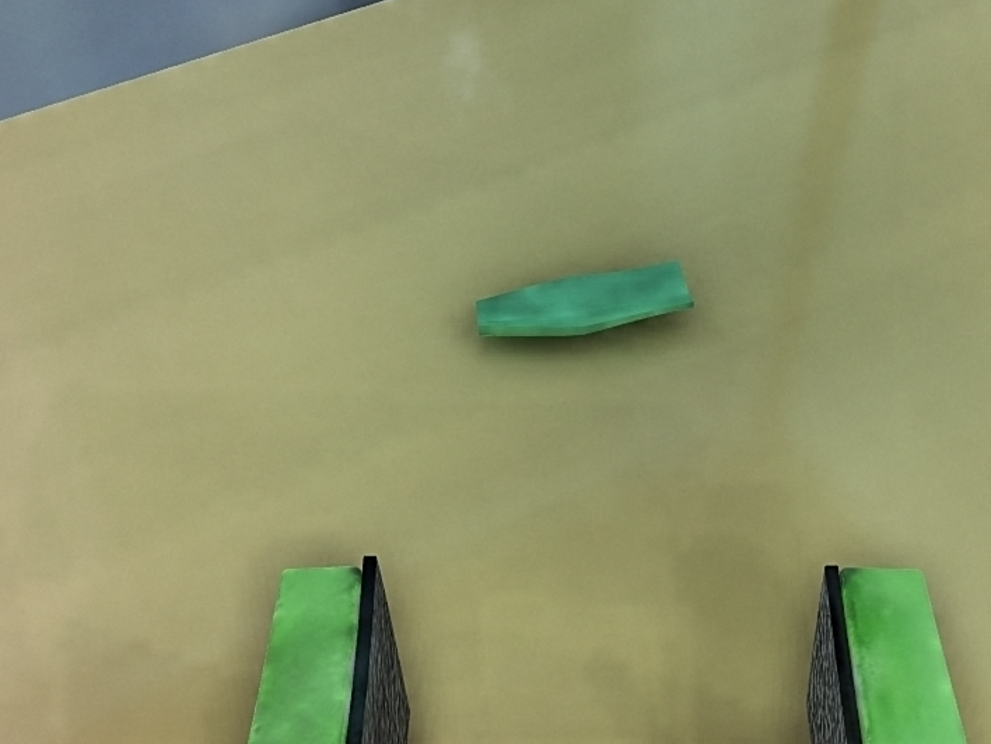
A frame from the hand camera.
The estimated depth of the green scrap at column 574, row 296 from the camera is 0.154 metres.
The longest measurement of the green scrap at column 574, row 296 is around 0.025 metres.
